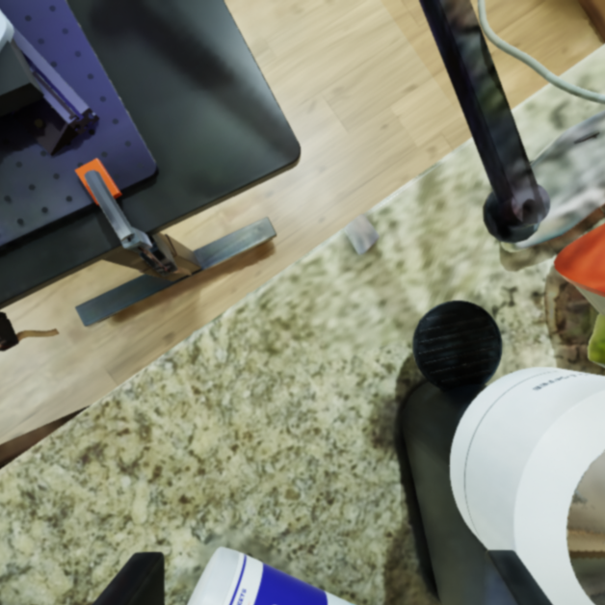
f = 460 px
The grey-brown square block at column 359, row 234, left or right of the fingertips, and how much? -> 25 mm right
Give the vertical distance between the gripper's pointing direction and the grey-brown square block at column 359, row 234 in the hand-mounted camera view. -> 149 mm up
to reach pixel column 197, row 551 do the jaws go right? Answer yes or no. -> No
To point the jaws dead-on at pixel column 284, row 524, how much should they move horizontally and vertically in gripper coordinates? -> 58 mm left, then 172 mm down
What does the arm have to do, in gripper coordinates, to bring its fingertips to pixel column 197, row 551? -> 151 mm left, then 196 mm down, then 366 mm forward
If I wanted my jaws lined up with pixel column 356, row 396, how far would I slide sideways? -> 23 mm right
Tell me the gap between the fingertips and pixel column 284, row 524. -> 419 mm
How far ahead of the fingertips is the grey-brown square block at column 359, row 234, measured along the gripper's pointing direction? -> 384 mm
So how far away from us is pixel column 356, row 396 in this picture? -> 520 mm
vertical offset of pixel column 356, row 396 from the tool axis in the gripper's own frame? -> 33 mm down
